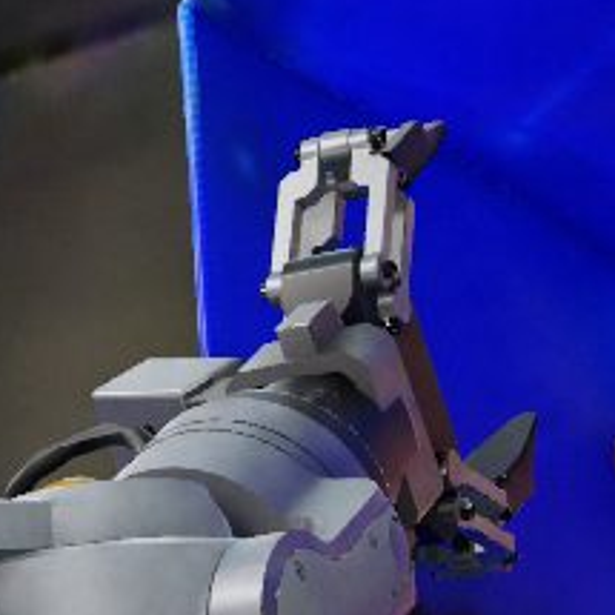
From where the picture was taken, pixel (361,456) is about 124 centimeters away.
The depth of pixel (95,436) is 126 centimeters.
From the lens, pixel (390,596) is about 118 centimeters away.
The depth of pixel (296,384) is 127 centimeters.
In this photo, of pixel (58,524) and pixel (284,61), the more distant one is pixel (284,61).
